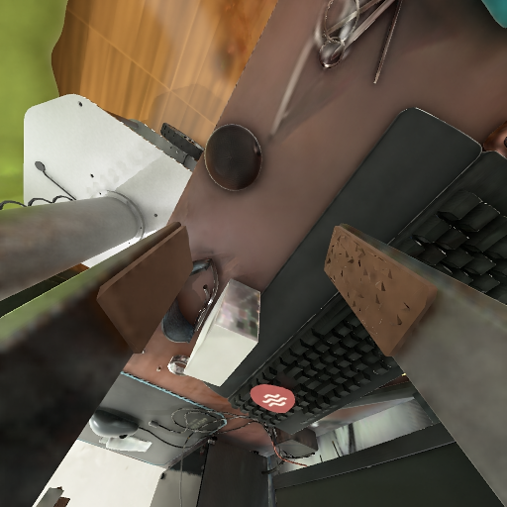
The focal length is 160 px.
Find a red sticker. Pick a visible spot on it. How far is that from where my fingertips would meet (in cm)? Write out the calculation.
Where the fingertips would meet: pixel (259, 248), depth ≈ 8.4 cm
Red sticker: pixel (272, 397), depth ≈ 26.9 cm
Ahead = object depth − fingertip depth = 26.9 − 8.4 = 18.5 cm
Right of the fingertips ≈ 2.9 cm
Down from the fingertips ≈ 24.1 cm
Straight-line distance = √(ahead² + right² + down²) = √(18.5² + 2.9² + 24.1²) = 30.5 cm
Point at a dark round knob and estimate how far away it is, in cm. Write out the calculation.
Location: (240, 154)
Edge pixels: (205, 157), (262, 157)
Size in pixels = 262 − 205 = 57 px
Actual size ≈ 5.3 cm
Distance from the camera = focal length × actual size ÷ size in pixels = 160 × 5.3 ÷ 57 = 14.9 cm
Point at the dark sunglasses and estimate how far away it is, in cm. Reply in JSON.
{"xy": [176, 321], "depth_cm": 23.9}
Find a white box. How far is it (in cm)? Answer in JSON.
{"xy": [219, 349], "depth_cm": 16.3}
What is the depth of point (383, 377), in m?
0.224
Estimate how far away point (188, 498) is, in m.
0.357
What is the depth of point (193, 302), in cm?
24.2
